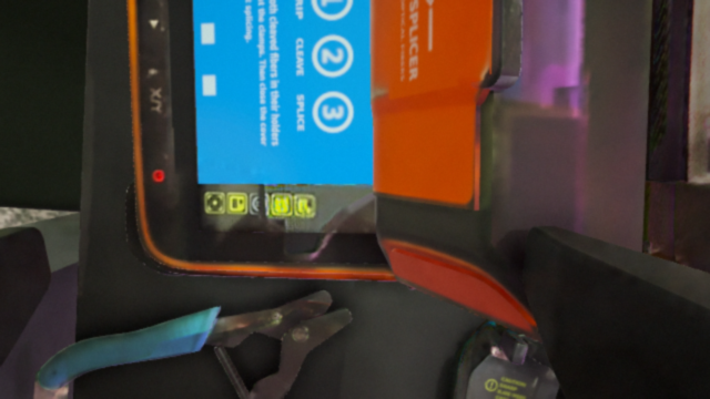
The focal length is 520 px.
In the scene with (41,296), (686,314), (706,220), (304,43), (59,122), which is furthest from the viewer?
(59,122)

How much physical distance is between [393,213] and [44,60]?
56.3 centimetres

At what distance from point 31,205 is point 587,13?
62.3cm

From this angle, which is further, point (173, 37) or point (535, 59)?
point (173, 37)

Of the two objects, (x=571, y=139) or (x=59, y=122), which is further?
(x=59, y=122)

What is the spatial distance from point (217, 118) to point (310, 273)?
5.8 centimetres

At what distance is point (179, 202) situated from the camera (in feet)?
0.558

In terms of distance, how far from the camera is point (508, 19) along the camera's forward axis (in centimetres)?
8.1

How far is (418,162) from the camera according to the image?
105mm

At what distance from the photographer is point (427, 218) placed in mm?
105

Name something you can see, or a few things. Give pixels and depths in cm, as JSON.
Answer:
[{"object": "blue handled wire stripper", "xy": [159, 341], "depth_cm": 23.9}]

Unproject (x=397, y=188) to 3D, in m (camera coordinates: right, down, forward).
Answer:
(0.009, -0.002, 0.114)

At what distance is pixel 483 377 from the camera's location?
0.229 m

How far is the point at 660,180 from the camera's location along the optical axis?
15.3cm

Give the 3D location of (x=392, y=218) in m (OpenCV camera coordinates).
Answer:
(0.008, 0.004, 0.119)

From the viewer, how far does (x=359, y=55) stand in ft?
0.521

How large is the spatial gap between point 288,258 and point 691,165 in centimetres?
11.6

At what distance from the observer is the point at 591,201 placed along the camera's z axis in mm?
88
